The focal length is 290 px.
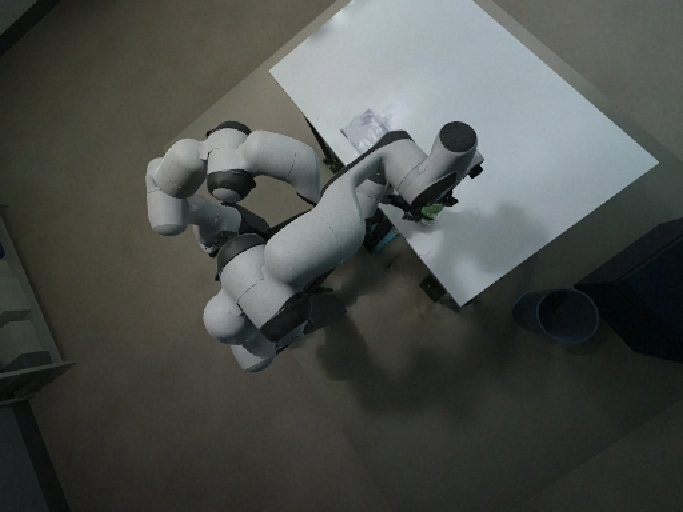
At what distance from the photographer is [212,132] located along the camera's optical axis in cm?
74.8

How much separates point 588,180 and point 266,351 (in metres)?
1.218

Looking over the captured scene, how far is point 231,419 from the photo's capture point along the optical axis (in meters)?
1.934

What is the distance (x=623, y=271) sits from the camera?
1.367 meters

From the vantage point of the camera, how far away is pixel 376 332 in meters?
1.830

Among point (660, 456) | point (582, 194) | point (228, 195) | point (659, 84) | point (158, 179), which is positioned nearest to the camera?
point (228, 195)

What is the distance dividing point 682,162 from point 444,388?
184.9 centimetres

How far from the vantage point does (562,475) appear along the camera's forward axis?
5.078ft

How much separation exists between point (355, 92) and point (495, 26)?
606 mm

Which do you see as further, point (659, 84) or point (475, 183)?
point (659, 84)

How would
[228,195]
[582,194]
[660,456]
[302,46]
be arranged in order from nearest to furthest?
1. [228,195]
2. [582,194]
3. [302,46]
4. [660,456]

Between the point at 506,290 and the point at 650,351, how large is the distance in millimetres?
665

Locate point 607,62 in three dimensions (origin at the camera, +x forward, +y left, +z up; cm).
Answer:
(178.5, -162.9, 118.8)

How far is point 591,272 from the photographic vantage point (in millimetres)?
1625

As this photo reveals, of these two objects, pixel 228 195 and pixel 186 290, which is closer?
pixel 228 195

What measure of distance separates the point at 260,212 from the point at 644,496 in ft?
8.790

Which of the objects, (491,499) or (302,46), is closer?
(302,46)

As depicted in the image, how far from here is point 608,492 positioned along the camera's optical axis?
150.0cm

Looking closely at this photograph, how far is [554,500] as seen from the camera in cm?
154.0

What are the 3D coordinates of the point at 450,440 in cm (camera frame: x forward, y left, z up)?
(167.1, -62.3, -105.8)

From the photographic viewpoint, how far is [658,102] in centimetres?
170.1

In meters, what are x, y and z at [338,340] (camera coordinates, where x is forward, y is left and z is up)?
(1.869, 0.021, -0.543)

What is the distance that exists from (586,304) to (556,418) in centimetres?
68.3
